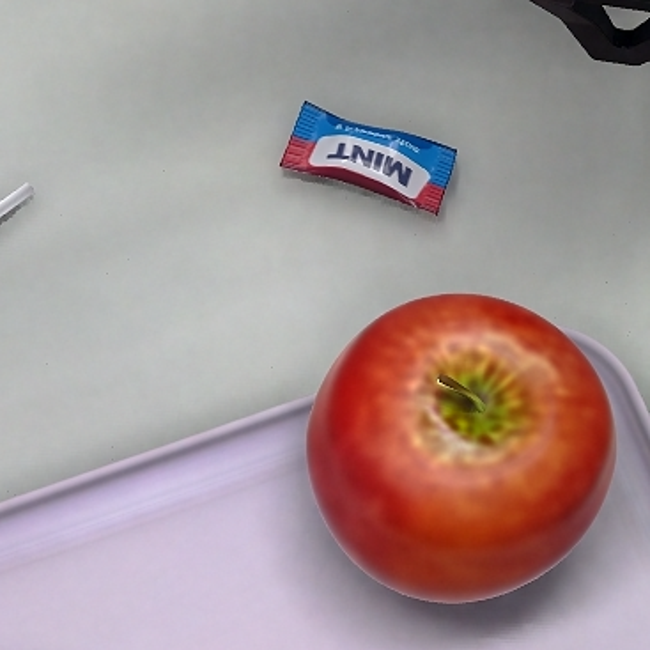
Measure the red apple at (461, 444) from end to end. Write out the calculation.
Real size: about 8.5 cm
Edges: (349, 557), (568, 338)
Apparent size = sqrt((568 - 349)^2 + (557 - 338)^2) = 310 px
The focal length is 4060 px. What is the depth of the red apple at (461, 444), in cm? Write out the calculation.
Depth = focal length * real size / apparent size = 4060 * 8.5 / 310 = 111.3 cm
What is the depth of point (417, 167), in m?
1.200
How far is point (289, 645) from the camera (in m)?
1.153
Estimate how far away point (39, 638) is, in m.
1.156
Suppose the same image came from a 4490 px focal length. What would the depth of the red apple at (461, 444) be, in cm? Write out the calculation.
Depth = focal length * real size / apparent size = 4490 * 8.5 / 310 = 123.1 cm
